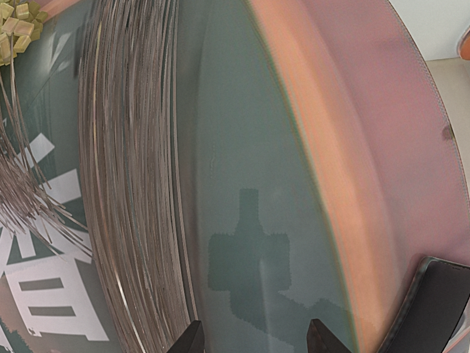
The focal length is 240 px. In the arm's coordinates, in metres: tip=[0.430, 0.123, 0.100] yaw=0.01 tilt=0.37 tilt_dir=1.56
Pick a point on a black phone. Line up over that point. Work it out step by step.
Black phone: pixel (423, 311)
Spot straight below the gripper: (252, 281)
Offset right in the image: about 0.133 m
Offset up in the image: about -0.041 m
Image right, in the arm's axes = (cos(yaw), sin(yaw)) = (cos(0.01), sin(0.01)) = (1.000, 0.010)
Image up, in the arm's axes = (-sin(yaw), cos(yaw)) = (-0.010, 1.000)
Move = offset right * image right + offset up * image up = 0.133 * (1.000, 0.010) + (-0.041) * (-0.010, 1.000) = (0.133, -0.040) m
Target = tip + move = (0.430, 0.123) + (0.133, -0.040) = (0.563, 0.083) m
Length of the move = sqrt(0.133^2 + (-0.040)^2) = 0.139 m
Lined up before moving (within 0.02 m)? 0.139 >= 0.02, so no
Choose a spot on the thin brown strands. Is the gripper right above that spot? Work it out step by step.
Thin brown strands: pixel (132, 210)
Spot straight below the gripper: (252, 281)
Offset right in the image: about -0.073 m
Offset up in the image: about 0.045 m
Image right, in the arm's axes = (cos(yaw), sin(yaw)) = (cos(0.01), sin(0.01)) = (1.000, 0.010)
Image up, in the arm's axes = (-sin(yaw), cos(yaw)) = (-0.010, 1.000)
Move = offset right * image right + offset up * image up = -0.073 * (1.000, 0.010) + 0.045 * (-0.010, 1.000) = (-0.073, 0.044) m
Target = tip + move = (0.430, 0.123) + (-0.073, 0.044) = (0.357, 0.167) m
Length of the move = sqrt((-0.073)^2 + 0.044^2) = 0.085 m
Lined up (within 0.02 m)? 0.085 >= 0.02, so no
